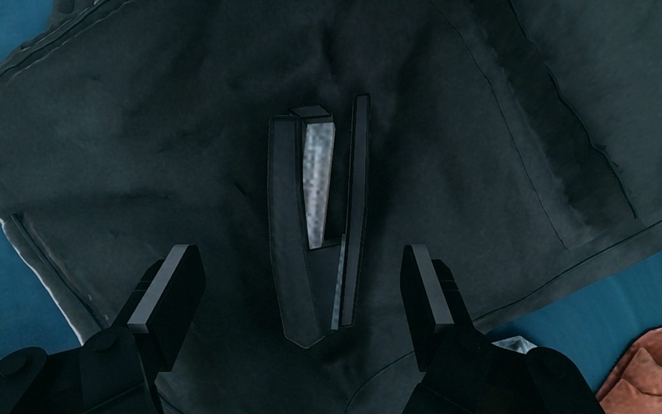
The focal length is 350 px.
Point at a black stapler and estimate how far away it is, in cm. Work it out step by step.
Pixel: (311, 270)
Edges: (313, 344), (320, 103)
Span in pixels = sqrt((320 - 313)^2 + (344 - 103)^2) = 241 px
Real span: about 12.4 cm
Distance = focal length * real span / span in pixels = 350 * 12.4 / 241 = 18.0 cm
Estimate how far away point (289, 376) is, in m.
0.204
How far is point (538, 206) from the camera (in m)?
0.190
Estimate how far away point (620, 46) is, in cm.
15.5
